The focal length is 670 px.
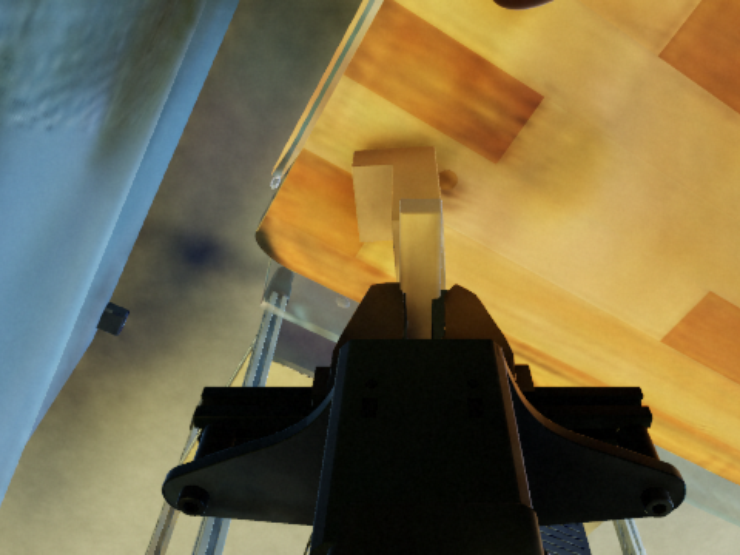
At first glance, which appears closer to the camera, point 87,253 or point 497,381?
point 497,381

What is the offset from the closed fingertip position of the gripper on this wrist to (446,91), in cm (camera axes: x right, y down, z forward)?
(1.2, -7.3, 4.1)

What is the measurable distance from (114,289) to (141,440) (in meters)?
0.288

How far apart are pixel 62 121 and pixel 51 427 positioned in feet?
3.262

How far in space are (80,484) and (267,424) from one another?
114.5cm

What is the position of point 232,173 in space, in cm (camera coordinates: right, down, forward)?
(-16.9, -12.8, 83.3)

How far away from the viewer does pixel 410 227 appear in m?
0.164

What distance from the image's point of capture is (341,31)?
737 mm

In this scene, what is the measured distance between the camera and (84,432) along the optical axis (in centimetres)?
108.0

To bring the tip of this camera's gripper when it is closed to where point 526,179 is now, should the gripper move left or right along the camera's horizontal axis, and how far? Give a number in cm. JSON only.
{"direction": "right", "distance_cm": 4.4}

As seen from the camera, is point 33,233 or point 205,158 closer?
point 33,233

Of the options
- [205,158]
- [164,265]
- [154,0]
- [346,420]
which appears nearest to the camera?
[346,420]

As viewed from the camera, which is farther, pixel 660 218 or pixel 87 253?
pixel 87 253

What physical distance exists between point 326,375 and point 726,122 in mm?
174

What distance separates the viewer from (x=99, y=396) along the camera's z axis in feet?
3.408

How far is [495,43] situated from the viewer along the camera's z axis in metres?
0.218

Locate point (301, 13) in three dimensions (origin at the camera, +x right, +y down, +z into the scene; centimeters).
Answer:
(-7.4, -28.7, 72.9)

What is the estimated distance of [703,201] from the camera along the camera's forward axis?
24.5 cm

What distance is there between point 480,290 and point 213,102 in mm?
601

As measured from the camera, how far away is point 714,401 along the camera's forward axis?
0.298 metres

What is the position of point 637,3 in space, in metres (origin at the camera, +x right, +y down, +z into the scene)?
(0.086, -0.088, 0.209)

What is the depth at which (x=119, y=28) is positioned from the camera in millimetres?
218

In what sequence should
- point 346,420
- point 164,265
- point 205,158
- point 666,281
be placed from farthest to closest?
point 164,265
point 205,158
point 666,281
point 346,420

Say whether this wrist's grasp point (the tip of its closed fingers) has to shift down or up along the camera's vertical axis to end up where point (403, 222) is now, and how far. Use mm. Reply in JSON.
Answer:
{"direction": "up", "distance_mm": 23}

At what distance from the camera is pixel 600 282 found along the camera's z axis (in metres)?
0.266

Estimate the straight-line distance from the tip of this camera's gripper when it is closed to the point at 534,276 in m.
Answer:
0.095
